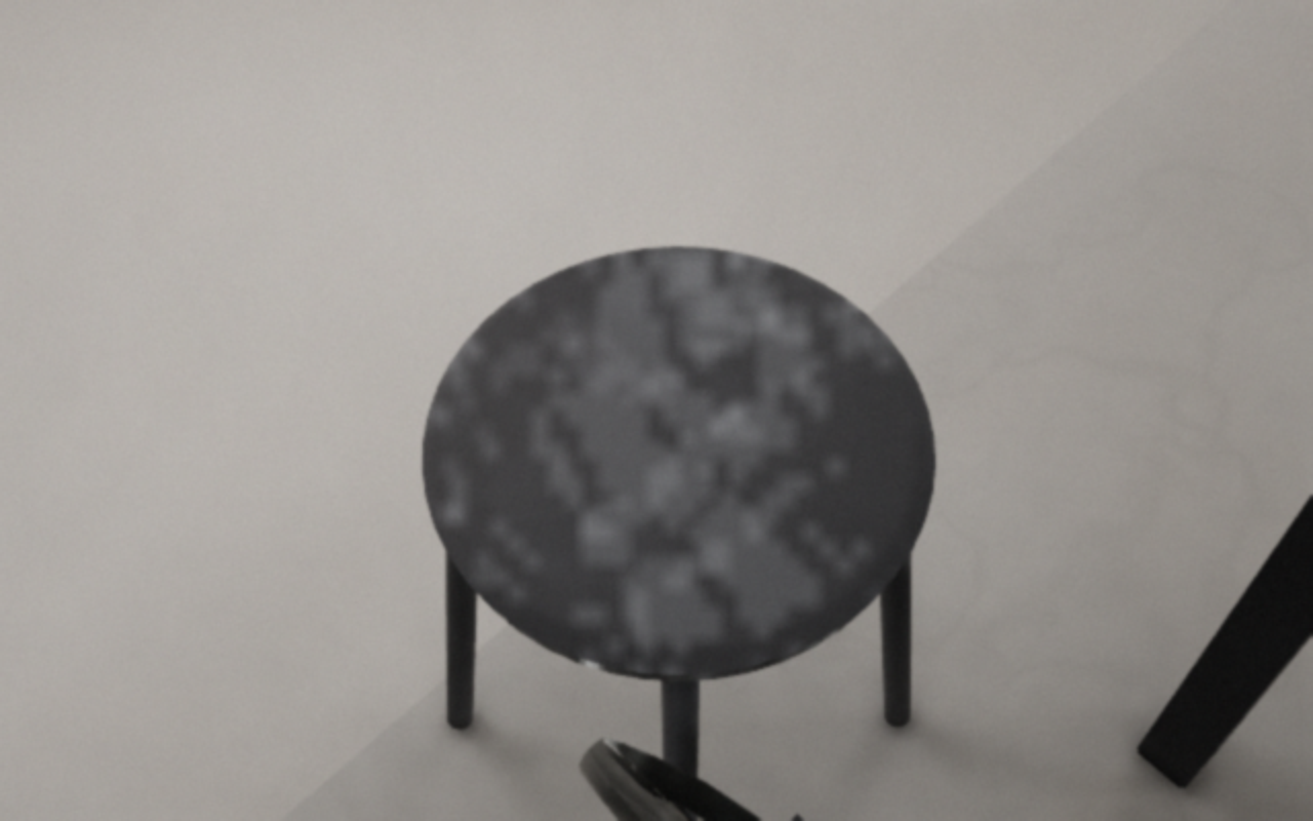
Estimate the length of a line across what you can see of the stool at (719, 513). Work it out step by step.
True span ≈ 30.8 cm
Endpoints: (425, 484), (919, 534)
Span in pixels = √((919 − 425)² + (534 − 484)²) = 497 px
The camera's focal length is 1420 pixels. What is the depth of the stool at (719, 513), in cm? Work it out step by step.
Depth = focal length × true span ÷ span in pixels = 1420 × 30.8 ÷ 497 = 88.0 cm
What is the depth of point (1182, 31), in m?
1.81
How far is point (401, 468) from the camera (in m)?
1.44
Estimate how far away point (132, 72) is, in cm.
179.0
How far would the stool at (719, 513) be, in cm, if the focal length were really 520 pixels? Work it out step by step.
Depth = focal length × true span ÷ span in pixels = 520 × 30.8 ÷ 497 = 32.2 cm
